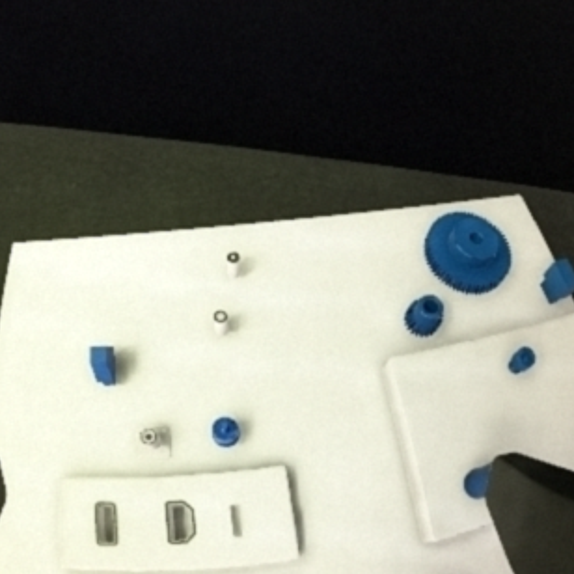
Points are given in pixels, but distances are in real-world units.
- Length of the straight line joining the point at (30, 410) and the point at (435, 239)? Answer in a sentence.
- It comes to 27.1 centimeters.
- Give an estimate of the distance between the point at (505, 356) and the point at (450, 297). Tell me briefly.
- Close to 5.6 centimeters.
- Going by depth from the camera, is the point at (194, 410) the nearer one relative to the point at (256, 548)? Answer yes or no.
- no
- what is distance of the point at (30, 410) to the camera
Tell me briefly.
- Close to 24.6 centimeters.
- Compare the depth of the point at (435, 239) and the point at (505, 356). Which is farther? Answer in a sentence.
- The point at (435, 239) is more distant.
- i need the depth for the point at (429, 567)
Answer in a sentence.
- I'd estimate 22.1 centimeters.
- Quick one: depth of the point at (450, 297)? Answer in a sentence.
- It's about 30.2 centimeters away.
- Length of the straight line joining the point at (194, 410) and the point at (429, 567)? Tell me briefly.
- Just about 15.2 centimeters.
